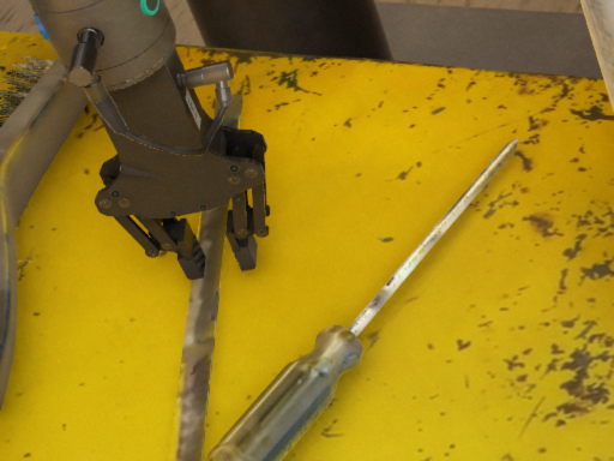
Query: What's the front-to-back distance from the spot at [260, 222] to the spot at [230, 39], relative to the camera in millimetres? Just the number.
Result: 314
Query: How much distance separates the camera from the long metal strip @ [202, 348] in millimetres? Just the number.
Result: 845
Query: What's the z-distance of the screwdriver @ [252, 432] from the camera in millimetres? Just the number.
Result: 754
